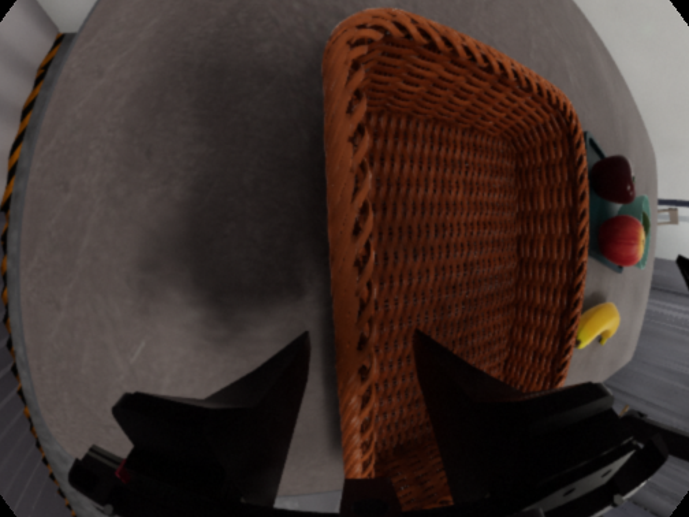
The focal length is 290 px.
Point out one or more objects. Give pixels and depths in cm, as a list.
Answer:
- red yellow fruit (617, 238): 24.6 cm
- brown wicker basket (555, 297): 18.0 cm
- yellow banana (609, 322): 26.8 cm
- dark purple fruit (618, 178): 21.6 cm

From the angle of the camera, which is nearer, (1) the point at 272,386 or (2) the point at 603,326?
(1) the point at 272,386

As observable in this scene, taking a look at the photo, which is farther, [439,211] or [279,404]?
[439,211]

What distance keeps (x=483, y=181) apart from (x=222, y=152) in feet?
0.554

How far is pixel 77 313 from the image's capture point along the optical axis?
104mm

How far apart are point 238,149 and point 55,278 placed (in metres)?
0.125

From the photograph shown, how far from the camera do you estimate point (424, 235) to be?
16.7 cm

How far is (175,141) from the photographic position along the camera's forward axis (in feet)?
0.381

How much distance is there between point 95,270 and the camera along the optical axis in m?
0.107

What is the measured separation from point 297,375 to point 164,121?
0.439 feet

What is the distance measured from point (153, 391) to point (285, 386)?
10.0cm

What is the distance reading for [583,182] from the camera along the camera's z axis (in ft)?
0.492

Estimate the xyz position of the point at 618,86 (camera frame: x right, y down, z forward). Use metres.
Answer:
(0.629, -0.393, 0.353)

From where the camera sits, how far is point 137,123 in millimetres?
107

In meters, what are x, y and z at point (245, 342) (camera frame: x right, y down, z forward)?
(-0.053, 0.045, 0.142)

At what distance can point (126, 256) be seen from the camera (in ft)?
0.373

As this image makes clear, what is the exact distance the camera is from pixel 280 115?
134 mm
